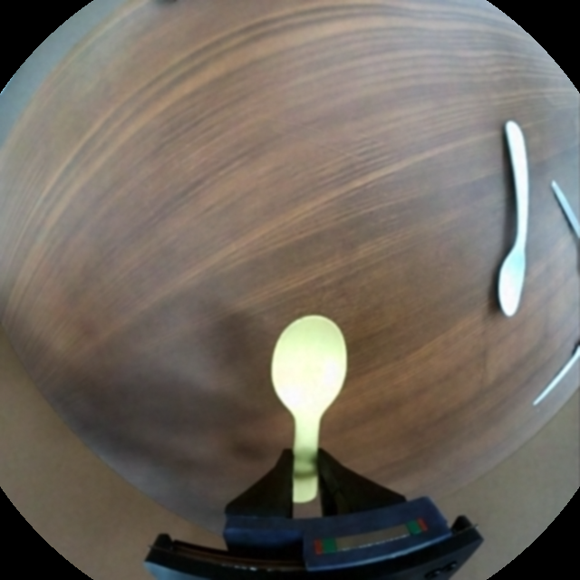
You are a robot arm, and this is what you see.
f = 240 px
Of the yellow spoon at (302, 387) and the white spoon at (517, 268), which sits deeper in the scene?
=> The white spoon.
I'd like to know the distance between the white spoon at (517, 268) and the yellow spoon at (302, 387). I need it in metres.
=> 0.192 m.
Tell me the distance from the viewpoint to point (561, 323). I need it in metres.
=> 0.156 m.
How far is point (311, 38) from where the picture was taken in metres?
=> 0.096 m.
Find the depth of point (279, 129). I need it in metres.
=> 0.117 m.
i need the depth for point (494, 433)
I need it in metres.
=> 0.200 m.
